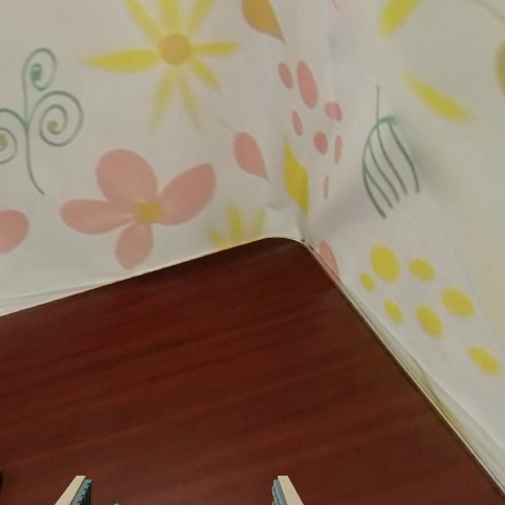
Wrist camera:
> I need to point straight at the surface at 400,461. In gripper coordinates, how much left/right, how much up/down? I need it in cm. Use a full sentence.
The in-plane displacement from the gripper axis to the surface at 400,461 amounts to 13.3 cm right and 2.2 cm down.
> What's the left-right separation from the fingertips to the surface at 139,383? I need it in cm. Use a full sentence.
The TCP must translate sideways to align with the surface at 139,383, by 4.5 cm left.
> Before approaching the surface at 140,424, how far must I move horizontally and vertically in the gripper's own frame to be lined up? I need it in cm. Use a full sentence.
To center the surface at 140,424 on the tool axis, the gripper moves 3.9 cm left and 2.1 cm down.
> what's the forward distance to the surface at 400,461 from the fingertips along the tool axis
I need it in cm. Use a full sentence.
Along the gripper's pointing direction, the surface at 400,461 lies ahead of the fingertips by 6.9 cm.
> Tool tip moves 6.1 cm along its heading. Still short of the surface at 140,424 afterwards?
Yes.
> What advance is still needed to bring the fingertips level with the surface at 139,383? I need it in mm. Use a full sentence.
The remaining forward travel before the fingers are even with the surface at 139,383 is 154 mm.
